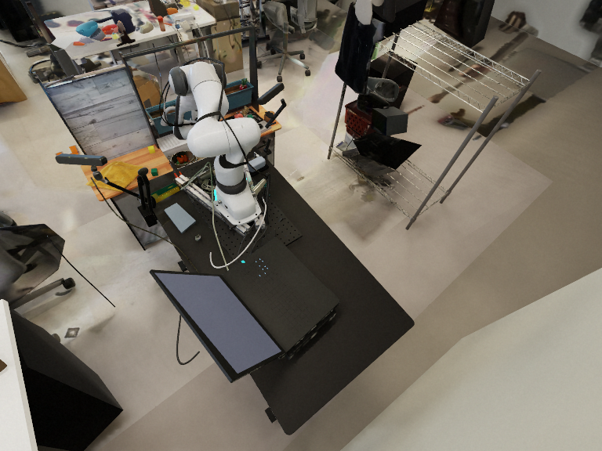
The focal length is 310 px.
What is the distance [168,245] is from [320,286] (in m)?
1.346

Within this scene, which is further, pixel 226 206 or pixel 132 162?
pixel 132 162

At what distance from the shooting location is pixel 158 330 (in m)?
1.766

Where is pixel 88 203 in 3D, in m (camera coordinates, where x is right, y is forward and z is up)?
(-1.515, 2.203, 0.154)

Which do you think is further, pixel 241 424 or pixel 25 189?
pixel 25 189

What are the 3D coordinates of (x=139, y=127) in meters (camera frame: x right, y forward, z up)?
(-0.870, 1.663, 0.529)

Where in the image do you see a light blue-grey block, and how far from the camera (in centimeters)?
(176, 218), 133.1 centimeters

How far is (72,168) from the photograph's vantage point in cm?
236.9

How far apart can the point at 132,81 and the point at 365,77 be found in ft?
4.262

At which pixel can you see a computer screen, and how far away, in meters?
[237,315], 0.952 meters

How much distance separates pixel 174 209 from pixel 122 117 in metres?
0.634

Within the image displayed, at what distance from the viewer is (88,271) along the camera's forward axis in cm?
192.5

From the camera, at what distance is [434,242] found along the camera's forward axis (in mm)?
2286

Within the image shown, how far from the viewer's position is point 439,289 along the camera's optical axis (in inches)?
81.62

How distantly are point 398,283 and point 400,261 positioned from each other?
16.7cm

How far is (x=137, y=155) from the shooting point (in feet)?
5.671

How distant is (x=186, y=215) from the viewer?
4.405 feet

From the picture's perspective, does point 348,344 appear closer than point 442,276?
Yes

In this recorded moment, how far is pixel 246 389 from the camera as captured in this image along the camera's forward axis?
1640 millimetres
